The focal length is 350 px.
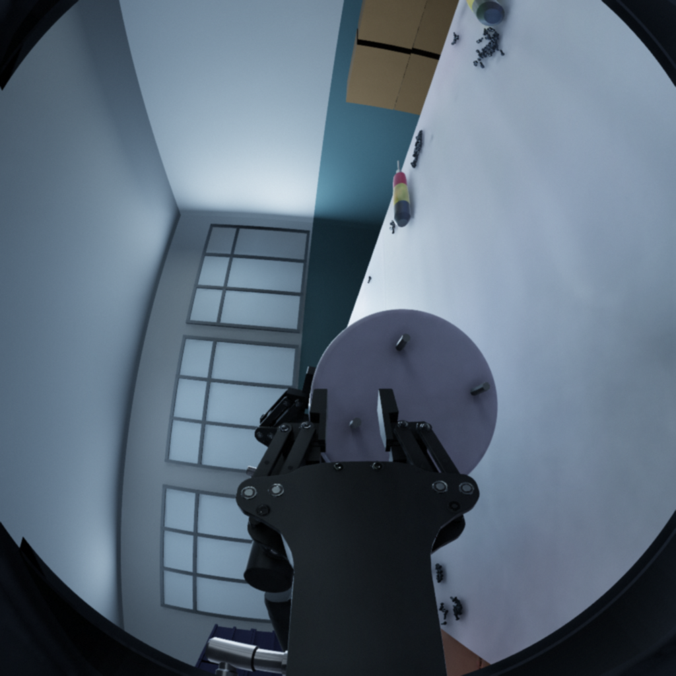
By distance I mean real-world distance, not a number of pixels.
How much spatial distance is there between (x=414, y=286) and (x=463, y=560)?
498mm

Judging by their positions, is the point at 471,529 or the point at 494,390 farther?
the point at 471,529

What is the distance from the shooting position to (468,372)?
10.42 inches

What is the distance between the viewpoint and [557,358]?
0.255 m

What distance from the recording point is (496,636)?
0.784 feet

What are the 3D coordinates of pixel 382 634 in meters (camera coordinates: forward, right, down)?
(0.070, 0.012, 0.081)

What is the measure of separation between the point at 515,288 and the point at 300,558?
327 mm

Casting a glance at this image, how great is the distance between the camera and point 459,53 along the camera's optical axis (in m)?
0.439

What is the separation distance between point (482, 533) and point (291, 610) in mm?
333

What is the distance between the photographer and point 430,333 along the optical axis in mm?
274

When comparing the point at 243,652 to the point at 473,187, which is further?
the point at 473,187

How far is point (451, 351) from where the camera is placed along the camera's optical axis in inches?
10.62

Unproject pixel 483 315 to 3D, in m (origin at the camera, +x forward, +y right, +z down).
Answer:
(0.394, 0.175, -0.027)

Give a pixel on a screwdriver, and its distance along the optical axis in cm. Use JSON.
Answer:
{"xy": [402, 208], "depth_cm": 70.5}

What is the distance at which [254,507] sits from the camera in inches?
4.34

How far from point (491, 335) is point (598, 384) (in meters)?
0.173

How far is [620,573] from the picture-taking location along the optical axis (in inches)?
5.45
